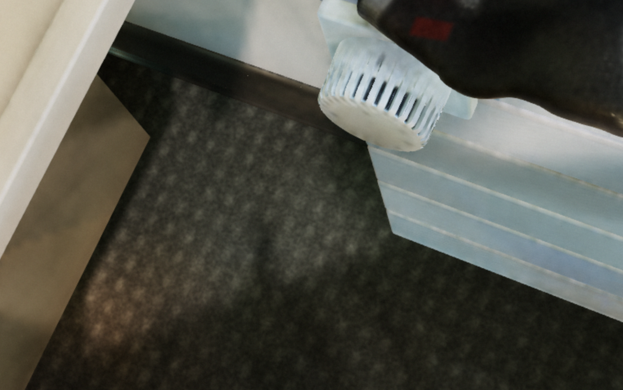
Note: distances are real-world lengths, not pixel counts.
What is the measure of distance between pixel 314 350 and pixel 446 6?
661 mm

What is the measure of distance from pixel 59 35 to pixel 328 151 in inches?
29.07

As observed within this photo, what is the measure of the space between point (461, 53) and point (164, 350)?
2.364 ft

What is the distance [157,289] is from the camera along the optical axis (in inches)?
43.18

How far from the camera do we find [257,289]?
1079 millimetres

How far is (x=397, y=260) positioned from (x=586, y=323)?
8.05 inches

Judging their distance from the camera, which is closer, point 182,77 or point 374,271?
point 374,271

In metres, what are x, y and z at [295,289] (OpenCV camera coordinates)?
(-0.017, 0.103, 1.072)

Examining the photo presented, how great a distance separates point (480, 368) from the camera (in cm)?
101.7

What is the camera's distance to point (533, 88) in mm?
416

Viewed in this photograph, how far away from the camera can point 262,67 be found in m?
1.037

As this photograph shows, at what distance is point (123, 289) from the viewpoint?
110.3cm

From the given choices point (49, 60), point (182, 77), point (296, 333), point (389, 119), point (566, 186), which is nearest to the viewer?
point (49, 60)

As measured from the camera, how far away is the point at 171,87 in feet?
3.848

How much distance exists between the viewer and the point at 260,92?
3.636 feet

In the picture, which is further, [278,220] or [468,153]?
[278,220]

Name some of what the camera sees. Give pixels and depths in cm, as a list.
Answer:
- thermostat knob (395, 115): 47.6 cm

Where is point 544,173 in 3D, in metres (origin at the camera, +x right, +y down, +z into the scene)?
(0.139, -0.013, 0.592)
